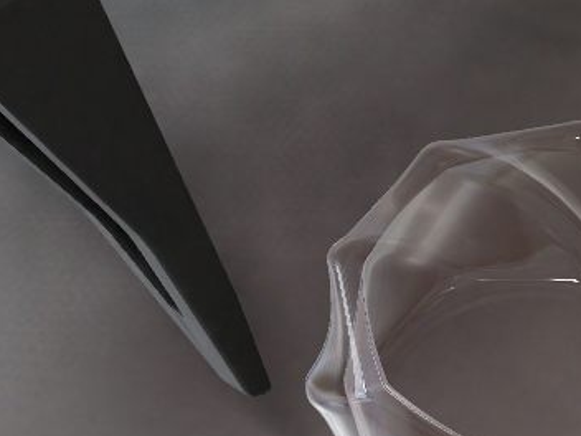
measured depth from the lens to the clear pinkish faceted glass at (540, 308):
14.2 inches.
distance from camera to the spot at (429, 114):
15.4 inches.
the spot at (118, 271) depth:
14.8 inches.
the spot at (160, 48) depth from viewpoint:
15.8 inches.
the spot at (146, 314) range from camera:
14.6 inches.
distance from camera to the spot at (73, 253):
14.9 inches.
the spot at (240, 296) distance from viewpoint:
14.7 inches.
